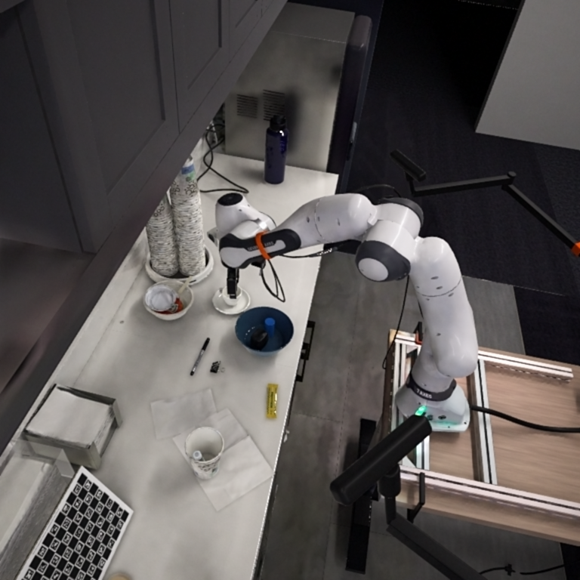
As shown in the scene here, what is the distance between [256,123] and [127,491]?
1547 millimetres

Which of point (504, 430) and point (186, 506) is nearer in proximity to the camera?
point (186, 506)

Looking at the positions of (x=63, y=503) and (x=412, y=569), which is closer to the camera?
(x=63, y=503)

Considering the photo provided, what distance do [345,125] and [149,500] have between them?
1586 mm

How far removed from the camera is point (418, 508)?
4.319 ft

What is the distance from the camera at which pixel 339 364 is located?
2.57 m

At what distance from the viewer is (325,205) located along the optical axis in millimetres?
1141

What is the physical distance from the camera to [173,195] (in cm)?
148.6

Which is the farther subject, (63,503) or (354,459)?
(354,459)

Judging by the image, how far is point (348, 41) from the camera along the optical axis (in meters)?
1.90

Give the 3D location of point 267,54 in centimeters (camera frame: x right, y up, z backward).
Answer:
(-8.6, 90.9, -194.6)

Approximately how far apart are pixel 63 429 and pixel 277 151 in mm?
1310

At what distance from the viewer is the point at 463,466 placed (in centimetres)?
143.8

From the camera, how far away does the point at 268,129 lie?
78.79 inches

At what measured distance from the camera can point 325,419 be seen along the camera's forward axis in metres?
2.34

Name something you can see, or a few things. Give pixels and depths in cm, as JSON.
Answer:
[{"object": "napkins", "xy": [76, 422], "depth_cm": 121.5}, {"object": "white paper napkin", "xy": [245, 455], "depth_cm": 128.3}]

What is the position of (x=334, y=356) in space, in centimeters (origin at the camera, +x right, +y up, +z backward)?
(23.2, -34.5, -260.0)

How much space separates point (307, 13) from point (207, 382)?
1.55m
